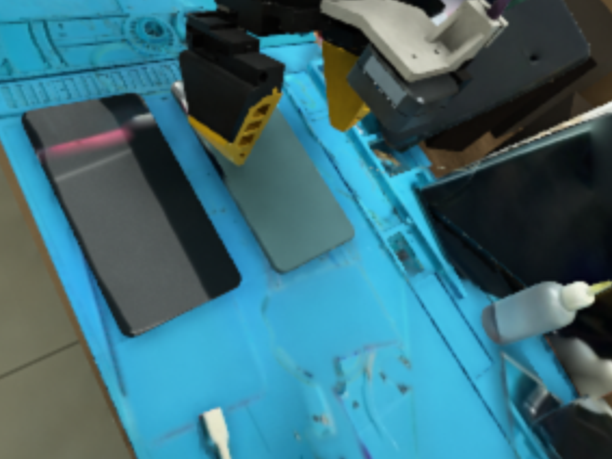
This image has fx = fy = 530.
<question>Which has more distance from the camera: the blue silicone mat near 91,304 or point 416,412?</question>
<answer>point 416,412</answer>
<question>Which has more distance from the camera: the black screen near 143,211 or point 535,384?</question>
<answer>point 535,384</answer>
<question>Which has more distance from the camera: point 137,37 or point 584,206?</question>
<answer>point 584,206</answer>
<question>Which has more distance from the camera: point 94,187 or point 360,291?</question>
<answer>point 360,291</answer>
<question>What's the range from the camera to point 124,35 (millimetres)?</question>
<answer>367 mm</answer>
